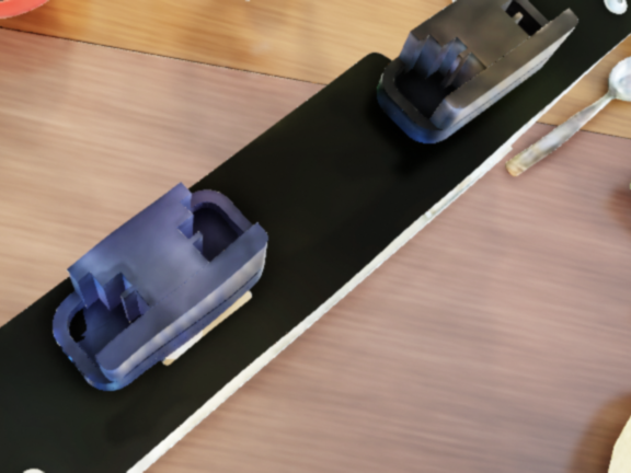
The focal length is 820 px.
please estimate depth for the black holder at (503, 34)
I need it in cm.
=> 38.4 centimetres.
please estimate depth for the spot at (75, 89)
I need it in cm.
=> 66.3 centimetres.
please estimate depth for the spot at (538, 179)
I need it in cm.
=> 72.5 centimetres.
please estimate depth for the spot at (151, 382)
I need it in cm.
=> 34.6 centimetres.
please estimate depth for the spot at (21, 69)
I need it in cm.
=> 65.9 centimetres.
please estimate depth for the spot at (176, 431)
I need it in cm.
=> 55.9 centimetres.
